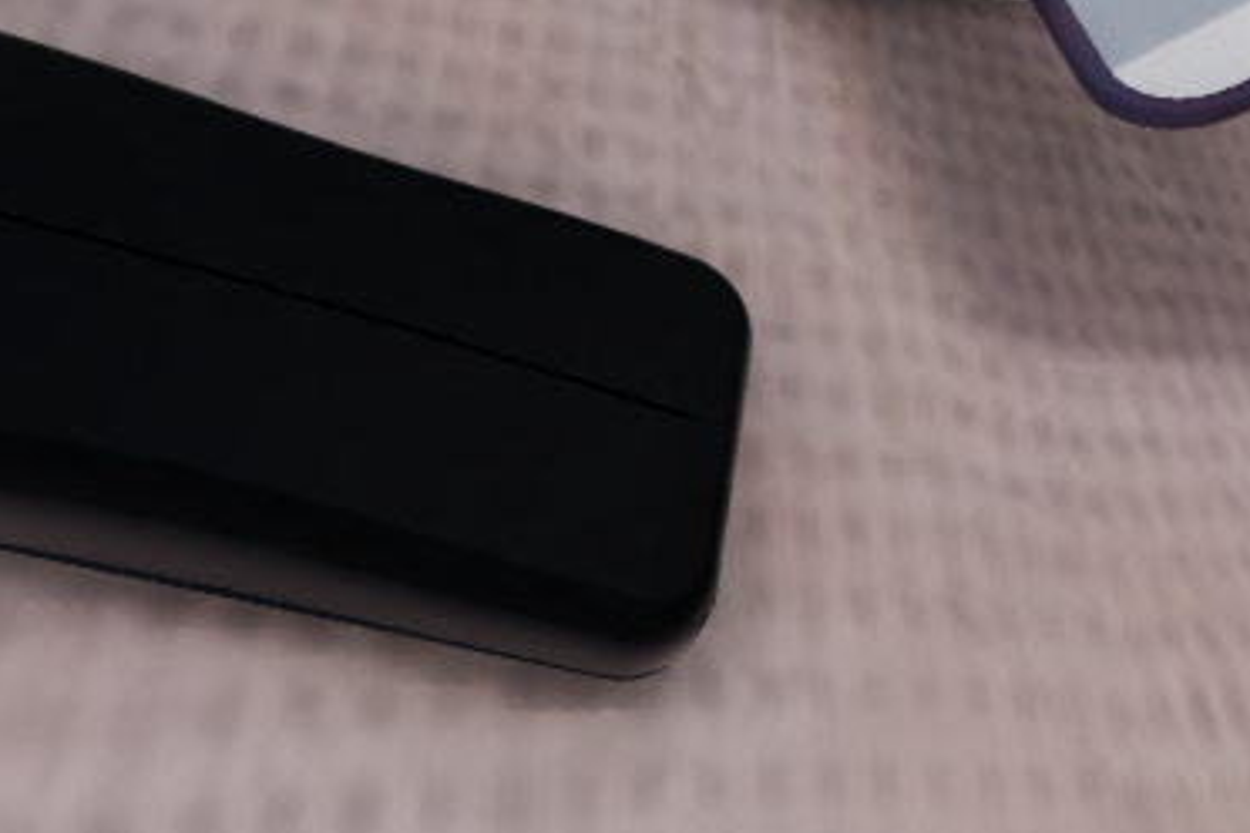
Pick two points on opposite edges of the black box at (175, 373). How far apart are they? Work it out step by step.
True span ≈ 5.3 cm
Edge pixels: (132, 577), (232, 107)
Span in the image = √((232 - 132)² + (577 - 107)²) = 481 px
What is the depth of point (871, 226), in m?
0.141
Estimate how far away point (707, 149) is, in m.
0.137
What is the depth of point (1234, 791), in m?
0.115
